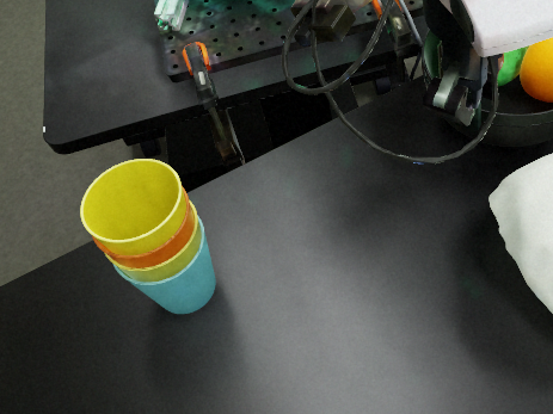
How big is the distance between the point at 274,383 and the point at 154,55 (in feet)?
1.402

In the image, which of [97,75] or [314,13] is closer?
[314,13]

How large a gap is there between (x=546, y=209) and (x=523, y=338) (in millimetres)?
110

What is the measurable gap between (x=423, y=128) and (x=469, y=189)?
0.090m

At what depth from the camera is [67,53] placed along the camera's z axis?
0.810 m

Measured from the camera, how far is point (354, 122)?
68.9 cm

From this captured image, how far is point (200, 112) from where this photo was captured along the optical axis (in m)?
0.732

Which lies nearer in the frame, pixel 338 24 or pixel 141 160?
pixel 338 24

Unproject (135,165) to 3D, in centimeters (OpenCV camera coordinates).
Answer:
(-11.1, -3.3, 52.1)

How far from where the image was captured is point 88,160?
175.7cm

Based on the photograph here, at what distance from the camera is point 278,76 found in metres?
0.721

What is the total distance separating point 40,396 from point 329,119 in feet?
1.709

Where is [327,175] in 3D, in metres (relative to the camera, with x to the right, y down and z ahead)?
(0.052, -0.031, 0.655)

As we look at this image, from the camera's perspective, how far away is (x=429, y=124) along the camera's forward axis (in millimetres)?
668

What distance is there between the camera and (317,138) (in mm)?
685

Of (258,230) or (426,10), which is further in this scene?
(258,230)

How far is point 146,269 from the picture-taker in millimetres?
505
